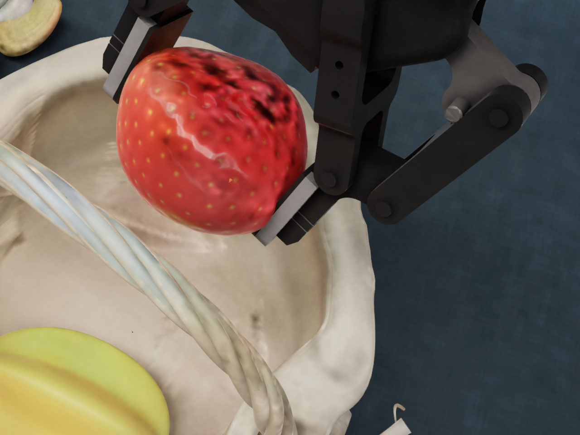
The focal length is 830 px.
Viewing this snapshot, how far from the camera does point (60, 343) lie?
371mm

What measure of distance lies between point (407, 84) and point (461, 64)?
1.005ft

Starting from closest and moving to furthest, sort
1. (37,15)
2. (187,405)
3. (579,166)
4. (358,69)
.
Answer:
(358,69), (187,405), (37,15), (579,166)

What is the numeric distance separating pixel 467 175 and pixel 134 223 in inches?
8.03

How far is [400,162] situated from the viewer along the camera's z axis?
0.26m

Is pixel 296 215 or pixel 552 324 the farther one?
pixel 552 324

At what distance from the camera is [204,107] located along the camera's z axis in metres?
0.26

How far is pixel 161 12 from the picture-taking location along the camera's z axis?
10.34 inches

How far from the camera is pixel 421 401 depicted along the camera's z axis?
46.2 centimetres

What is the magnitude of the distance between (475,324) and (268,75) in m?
0.26

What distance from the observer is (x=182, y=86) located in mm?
257

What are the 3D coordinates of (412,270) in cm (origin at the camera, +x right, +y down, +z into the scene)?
(7.1, 3.1, 48.6)

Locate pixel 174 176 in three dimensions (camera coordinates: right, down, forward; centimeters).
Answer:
(-3.5, -1.3, 25.5)

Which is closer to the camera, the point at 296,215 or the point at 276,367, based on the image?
the point at 296,215

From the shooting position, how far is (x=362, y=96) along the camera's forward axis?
0.24 metres

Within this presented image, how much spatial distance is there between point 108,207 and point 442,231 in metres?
0.19

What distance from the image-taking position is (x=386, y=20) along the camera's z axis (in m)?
0.22
